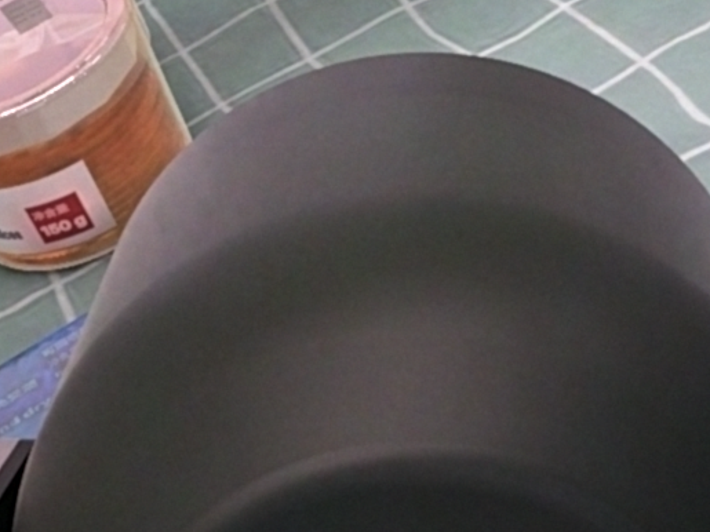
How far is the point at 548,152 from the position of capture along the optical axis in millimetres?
142

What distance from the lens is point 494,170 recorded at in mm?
134

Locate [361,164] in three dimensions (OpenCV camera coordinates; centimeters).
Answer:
(0.1, -0.9, 13.5)

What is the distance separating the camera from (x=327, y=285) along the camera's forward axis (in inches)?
4.67

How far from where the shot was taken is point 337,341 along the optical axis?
11.5 centimetres

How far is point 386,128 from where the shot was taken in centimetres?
14.4

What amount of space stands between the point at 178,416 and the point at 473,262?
0.025m

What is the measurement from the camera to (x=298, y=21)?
22.83 inches

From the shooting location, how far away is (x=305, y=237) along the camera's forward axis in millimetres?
123

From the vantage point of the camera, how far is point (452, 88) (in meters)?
0.156

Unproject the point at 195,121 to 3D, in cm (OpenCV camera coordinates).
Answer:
(-5.6, -5.1, 55.2)

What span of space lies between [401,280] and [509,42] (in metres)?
0.420

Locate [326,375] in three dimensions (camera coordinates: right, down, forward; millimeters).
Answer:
(-2, 8, 114)

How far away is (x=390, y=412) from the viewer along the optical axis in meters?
0.112
